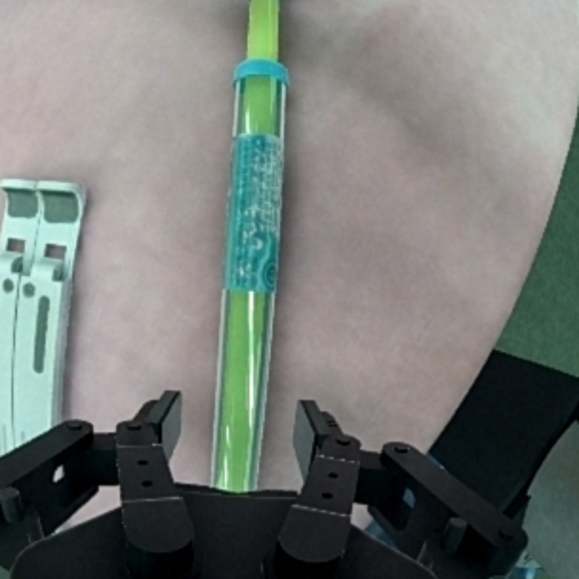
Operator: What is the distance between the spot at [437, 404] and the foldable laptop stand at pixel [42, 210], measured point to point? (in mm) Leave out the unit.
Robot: 274
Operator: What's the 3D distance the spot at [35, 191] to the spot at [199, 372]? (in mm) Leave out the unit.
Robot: 145
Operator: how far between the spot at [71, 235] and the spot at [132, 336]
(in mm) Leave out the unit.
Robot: 69
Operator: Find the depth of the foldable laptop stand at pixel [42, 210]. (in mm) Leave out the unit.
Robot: 174
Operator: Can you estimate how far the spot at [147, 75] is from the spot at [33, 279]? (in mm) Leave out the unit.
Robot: 142
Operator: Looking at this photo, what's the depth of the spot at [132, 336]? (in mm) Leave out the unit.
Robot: 188
